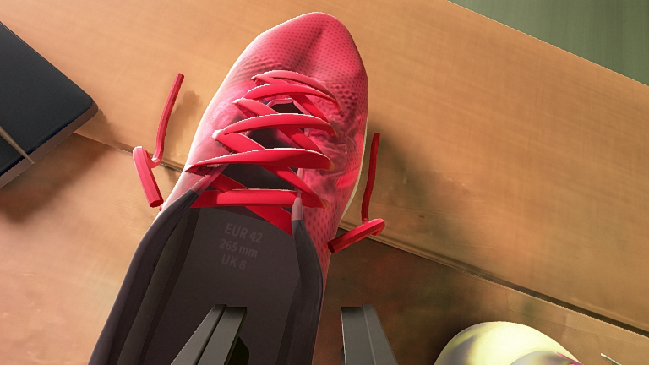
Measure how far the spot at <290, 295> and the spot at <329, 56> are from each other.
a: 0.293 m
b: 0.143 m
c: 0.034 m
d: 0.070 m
b
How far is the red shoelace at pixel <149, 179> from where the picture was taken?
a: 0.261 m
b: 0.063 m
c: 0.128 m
c
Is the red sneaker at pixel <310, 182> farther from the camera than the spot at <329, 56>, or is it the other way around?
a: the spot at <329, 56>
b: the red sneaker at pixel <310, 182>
a
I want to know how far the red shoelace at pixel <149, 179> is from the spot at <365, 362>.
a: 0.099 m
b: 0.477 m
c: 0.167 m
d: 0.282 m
a
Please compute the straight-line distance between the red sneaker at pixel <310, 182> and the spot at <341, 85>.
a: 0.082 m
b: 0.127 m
a
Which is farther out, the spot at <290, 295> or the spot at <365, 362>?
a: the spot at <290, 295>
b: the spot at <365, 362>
a
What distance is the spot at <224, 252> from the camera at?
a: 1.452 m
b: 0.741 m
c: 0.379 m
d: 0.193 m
d
